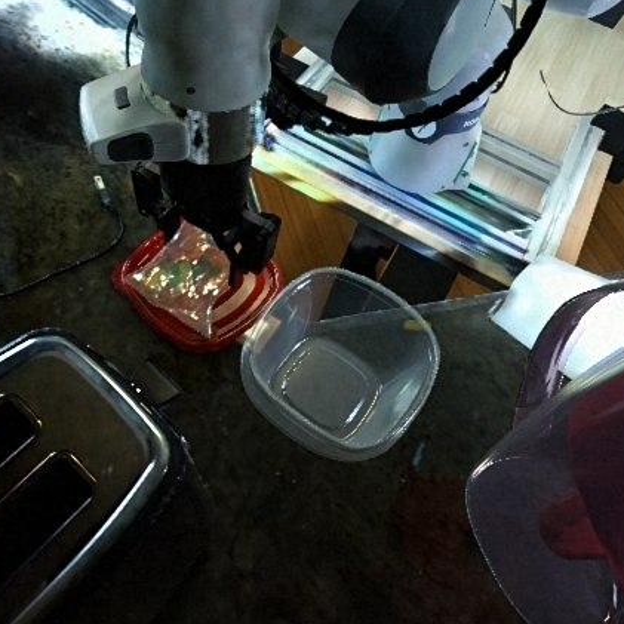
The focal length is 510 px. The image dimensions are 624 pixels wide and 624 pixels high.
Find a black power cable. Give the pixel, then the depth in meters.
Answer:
[100, 183], 0.590 meters

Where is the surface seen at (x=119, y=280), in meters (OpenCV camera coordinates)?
(-0.211, -0.035, 0.546)

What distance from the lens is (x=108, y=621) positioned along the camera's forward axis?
0.30 metres

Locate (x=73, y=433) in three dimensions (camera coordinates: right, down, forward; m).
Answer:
(-0.139, 0.070, 0.290)

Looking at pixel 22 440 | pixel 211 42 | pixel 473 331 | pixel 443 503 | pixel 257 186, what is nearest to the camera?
pixel 211 42

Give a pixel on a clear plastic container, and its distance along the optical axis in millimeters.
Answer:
[334,377], 538 millimeters

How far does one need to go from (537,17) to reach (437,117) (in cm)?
8.0

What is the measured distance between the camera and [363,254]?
921mm

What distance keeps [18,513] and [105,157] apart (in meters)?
0.23

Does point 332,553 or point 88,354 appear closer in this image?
point 88,354

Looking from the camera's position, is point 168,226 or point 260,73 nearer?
point 260,73

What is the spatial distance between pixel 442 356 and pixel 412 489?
0.492 ft

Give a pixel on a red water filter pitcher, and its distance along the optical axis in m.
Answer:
(555, 510), 0.367 m

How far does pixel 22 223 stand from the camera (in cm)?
56.3

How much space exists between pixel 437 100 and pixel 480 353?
0.33 m

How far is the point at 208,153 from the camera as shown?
34.7 cm

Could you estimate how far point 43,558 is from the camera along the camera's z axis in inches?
10.17

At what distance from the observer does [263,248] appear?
43.8 centimetres

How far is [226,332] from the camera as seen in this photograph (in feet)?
1.77

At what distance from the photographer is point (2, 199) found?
574 millimetres
